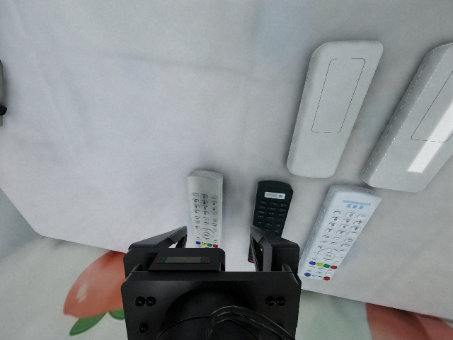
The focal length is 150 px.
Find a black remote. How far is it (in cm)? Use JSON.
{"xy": [265, 216], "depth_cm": 21.8}
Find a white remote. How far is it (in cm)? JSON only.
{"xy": [201, 193], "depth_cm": 21.5}
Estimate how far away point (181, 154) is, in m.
0.22
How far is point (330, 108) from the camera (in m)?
0.14
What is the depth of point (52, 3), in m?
0.16
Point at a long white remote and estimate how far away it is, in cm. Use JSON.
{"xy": [335, 217], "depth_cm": 19.4}
